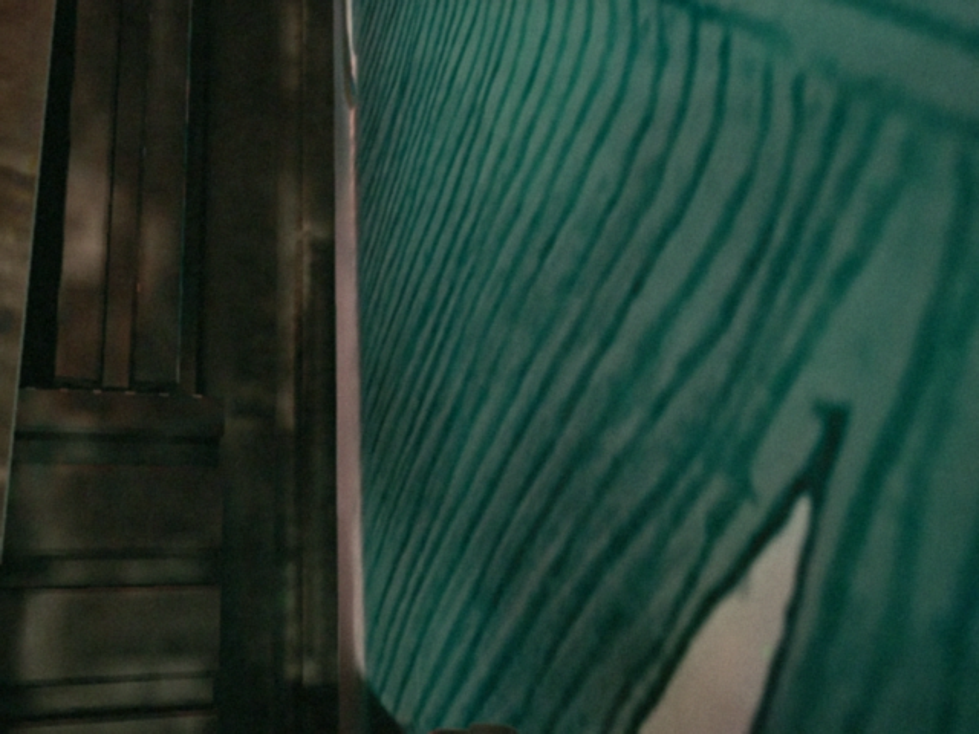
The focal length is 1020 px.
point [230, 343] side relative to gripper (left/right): Left
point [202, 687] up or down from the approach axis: Down
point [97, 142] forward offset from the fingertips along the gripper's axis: 0.197 m
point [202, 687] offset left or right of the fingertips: Left 0.071 m
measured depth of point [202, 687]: 0.258 m
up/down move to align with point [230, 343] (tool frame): Down 0.069 m
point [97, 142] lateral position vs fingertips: Left 0.103 m
